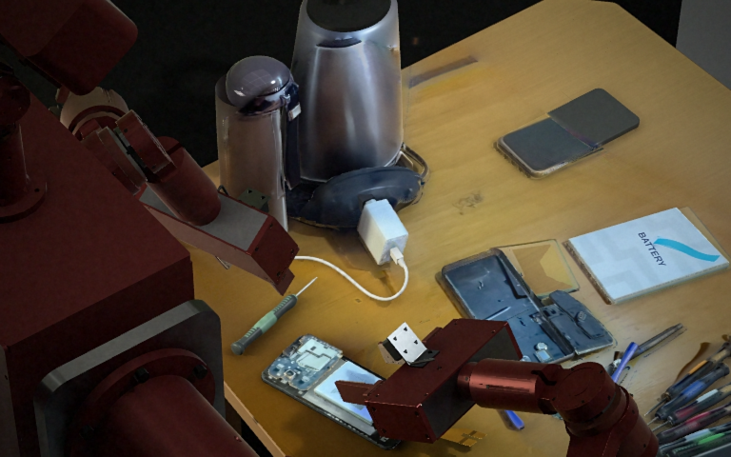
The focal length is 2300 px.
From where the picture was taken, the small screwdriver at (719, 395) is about two hundred thirty centimetres away.
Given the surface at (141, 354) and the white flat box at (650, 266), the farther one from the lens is the white flat box at (650, 266).
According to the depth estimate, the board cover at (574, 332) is two hundred thirty-seven centimetres from the camera.
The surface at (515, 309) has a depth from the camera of two hundred forty centimetres.
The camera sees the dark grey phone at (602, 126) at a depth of two hundred sixty centimetres.
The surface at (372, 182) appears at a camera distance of two hundred forty-six centimetres.
